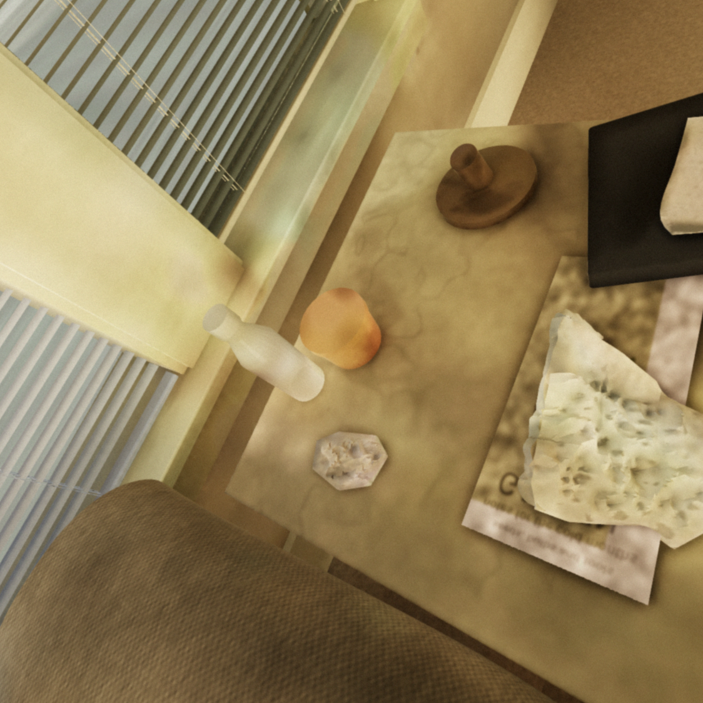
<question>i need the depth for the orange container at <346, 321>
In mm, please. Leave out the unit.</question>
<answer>432</answer>
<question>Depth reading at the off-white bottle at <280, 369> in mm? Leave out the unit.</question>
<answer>420</answer>
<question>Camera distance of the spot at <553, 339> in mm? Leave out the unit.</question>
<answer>331</answer>
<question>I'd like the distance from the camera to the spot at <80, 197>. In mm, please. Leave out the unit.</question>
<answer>471</answer>
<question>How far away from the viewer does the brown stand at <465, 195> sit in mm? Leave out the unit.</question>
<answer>473</answer>
